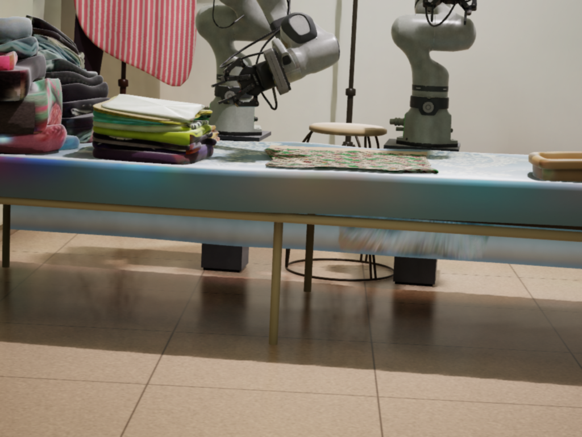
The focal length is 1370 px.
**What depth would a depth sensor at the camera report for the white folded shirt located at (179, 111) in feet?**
Roughly 11.7ft.

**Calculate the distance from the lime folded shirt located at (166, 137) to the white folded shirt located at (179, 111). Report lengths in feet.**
Roughly 0.5ft.

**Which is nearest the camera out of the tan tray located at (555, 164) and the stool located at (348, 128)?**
The tan tray.

